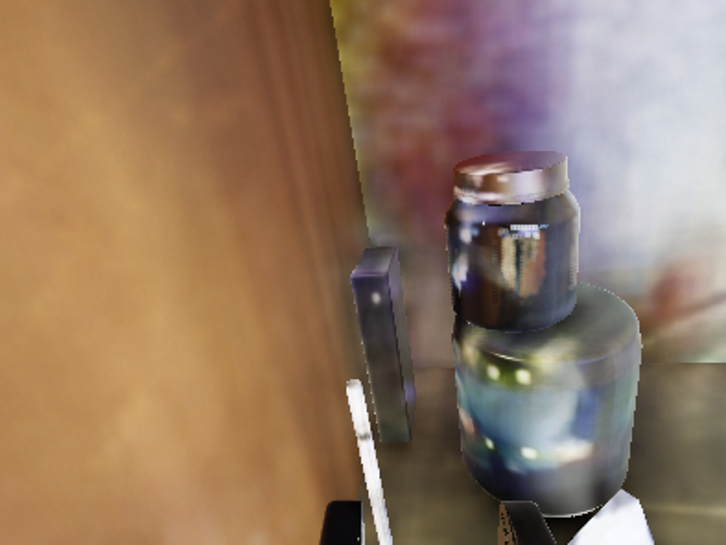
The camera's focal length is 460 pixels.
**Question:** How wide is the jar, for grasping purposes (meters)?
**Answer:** 0.061 meters

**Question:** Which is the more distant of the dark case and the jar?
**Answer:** the dark case

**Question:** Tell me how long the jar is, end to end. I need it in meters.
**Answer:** 0.089 meters

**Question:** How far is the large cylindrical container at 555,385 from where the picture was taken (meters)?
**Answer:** 0.205 meters

